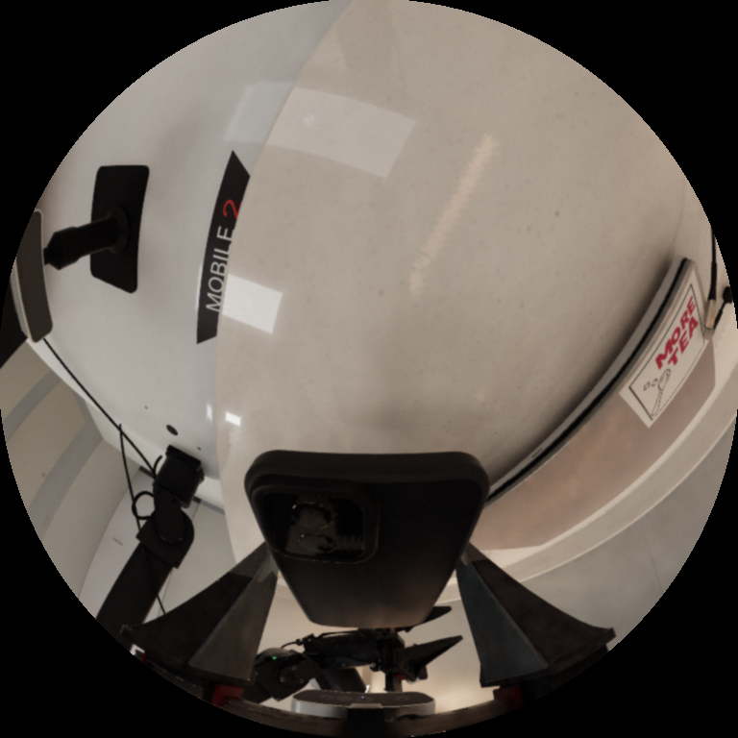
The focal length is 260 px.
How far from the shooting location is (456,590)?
1.606 feet

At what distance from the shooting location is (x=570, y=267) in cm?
8.4

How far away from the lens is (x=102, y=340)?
180 millimetres

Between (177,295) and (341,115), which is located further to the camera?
(177,295)

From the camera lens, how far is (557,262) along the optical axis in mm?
84

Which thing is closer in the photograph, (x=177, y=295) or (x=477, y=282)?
(x=477, y=282)

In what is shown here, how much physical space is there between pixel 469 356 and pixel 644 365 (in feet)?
0.359

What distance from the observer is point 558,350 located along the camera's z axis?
0.108 metres

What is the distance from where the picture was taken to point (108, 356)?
0.630 feet

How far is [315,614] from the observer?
0.104 metres

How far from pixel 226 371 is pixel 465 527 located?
13.7 cm

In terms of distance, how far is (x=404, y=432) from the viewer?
145 mm

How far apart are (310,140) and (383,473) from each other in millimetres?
116

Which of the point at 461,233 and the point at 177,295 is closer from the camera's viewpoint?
the point at 461,233

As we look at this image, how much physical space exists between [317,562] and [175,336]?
0.664ft

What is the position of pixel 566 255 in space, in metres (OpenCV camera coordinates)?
(0.087, -0.050, 0.081)

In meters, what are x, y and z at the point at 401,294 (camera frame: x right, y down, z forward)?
(0.013, -0.030, 0.100)
